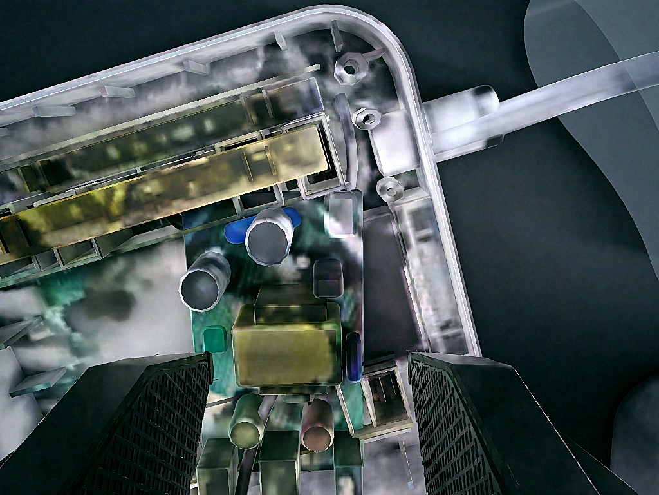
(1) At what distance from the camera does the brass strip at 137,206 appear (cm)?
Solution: 9.8 centimeters.
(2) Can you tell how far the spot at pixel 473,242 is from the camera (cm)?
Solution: 12.9 centimeters.
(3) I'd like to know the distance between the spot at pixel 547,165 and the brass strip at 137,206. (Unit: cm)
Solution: 9.0 centimeters.
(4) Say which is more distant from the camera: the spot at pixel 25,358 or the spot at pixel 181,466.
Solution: The spot at pixel 25,358.
